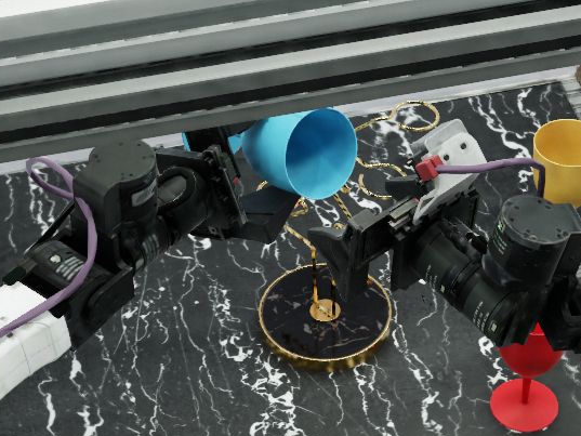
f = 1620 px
The distance from the camera to pixel 176,233 is 1.41 m.
The depth of pixel 127,2 is 0.73 m.
The distance from the camera to pixel 444,234 is 1.32 m.
Measured in 3D, the distance from pixel 95,322 to the gold wine glass rack at 325,322 is 0.58 m.
The distance between the lens and the gold wine glass rack at 325,322 is 1.89 m.
Of pixel 95,322 and pixel 57,208, the more distant from the viewpoint is pixel 57,208.
The vector from pixel 176,233 to pixel 238,401 has a length of 0.47 m.
